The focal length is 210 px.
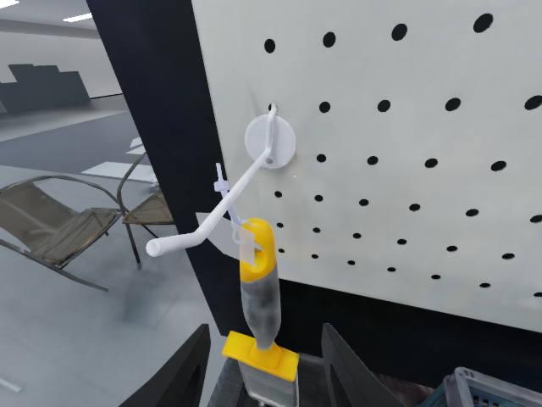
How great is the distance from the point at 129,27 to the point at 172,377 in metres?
0.21

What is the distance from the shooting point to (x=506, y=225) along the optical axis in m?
0.12

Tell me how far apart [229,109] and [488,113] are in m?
0.13

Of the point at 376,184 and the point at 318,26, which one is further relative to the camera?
the point at 376,184

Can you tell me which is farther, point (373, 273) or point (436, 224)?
point (373, 273)

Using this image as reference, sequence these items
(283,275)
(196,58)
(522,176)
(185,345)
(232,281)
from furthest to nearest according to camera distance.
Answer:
(232,281)
(283,275)
(196,58)
(522,176)
(185,345)

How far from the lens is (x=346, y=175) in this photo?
0.13 metres

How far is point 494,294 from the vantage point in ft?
0.48

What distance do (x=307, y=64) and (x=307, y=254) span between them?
0.14 meters

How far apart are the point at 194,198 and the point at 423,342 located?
0.34 metres

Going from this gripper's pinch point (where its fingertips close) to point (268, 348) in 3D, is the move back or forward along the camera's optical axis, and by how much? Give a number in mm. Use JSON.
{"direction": "forward", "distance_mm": 50}

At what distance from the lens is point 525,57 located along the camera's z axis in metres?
0.08

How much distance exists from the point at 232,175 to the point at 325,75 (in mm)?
87

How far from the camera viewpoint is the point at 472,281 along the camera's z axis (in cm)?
14.7

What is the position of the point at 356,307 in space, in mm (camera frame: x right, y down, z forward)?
(109, 132, 267)

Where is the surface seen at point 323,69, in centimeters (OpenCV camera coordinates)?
(2.6, -6.6, 10.5)

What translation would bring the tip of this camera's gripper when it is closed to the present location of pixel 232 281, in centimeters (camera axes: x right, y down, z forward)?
(-5.3, 5.1, 20.1)

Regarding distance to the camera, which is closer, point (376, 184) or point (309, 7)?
point (309, 7)

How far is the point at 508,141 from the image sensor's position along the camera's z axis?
0.10 metres

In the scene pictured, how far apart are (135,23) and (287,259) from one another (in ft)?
0.70

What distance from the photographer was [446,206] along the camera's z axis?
4.87 inches

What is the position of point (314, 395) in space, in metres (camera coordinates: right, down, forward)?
(0.069, 0.304, 0.334)

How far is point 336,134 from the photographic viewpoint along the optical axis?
0.392ft

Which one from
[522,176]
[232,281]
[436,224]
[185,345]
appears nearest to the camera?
[185,345]

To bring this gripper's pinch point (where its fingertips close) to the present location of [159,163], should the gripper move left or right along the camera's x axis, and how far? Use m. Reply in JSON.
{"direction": "left", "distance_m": 0.110}

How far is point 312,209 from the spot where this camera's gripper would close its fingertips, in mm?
83

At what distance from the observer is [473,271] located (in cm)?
14.2
